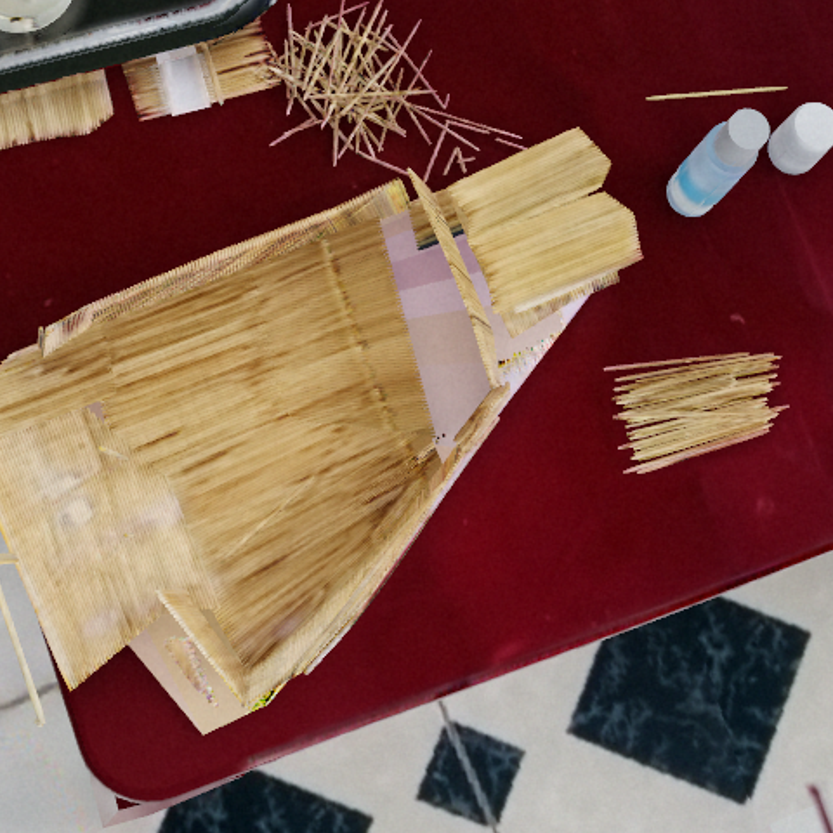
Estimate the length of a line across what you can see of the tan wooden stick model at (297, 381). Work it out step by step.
Actual span ≈ 15.3 cm
Opposite edges: (239, 242), (383, 584)
Span in pixels = √((383 - 239)² + (584 - 242)²) = 371 px
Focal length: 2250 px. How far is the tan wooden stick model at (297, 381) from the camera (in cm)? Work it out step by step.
Depth = focal length · actual span / span in pixels = 2250 · 15.3 / 371 = 92.8 cm
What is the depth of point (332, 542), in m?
0.908
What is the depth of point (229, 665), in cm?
87.4
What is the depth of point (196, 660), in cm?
91.3
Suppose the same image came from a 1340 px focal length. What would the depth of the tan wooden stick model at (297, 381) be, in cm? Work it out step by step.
Depth = focal length · actual span / span in pixels = 1340 · 15.3 / 371 = 55.3 cm
